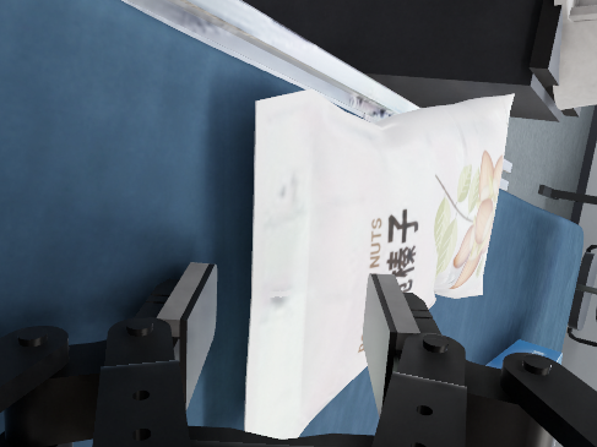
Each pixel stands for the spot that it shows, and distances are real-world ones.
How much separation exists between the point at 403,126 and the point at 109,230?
0.371ft

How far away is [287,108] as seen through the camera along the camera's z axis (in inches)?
6.08

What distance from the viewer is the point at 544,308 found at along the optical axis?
0.671 meters

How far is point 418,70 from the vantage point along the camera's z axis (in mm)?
479

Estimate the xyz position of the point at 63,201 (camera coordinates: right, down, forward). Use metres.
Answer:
(-0.051, -0.005, 0.124)

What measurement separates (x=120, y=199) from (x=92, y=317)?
2.9cm

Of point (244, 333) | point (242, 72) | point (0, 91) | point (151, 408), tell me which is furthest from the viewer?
point (244, 333)

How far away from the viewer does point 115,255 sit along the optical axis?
13.9 centimetres

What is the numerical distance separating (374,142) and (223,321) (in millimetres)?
75

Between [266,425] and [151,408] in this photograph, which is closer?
[151,408]

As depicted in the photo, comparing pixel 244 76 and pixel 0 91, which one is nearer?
pixel 0 91

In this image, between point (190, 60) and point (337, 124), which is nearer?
point (190, 60)

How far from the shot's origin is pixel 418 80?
490 mm

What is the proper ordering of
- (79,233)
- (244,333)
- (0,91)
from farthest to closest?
(244,333) → (79,233) → (0,91)

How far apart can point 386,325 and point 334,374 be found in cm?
7.6

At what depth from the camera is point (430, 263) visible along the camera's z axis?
0.709 feet

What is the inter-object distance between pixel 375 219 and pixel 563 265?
24.67 inches

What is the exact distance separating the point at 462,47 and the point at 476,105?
22.5 centimetres

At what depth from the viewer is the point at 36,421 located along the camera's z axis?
10.7 centimetres

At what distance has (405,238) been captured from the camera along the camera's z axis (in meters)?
0.198

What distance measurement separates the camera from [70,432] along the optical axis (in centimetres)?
11.0

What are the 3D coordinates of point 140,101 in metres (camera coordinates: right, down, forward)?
(-0.038, -0.029, 0.135)

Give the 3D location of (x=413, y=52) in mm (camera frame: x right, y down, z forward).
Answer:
(100, -149, 483)
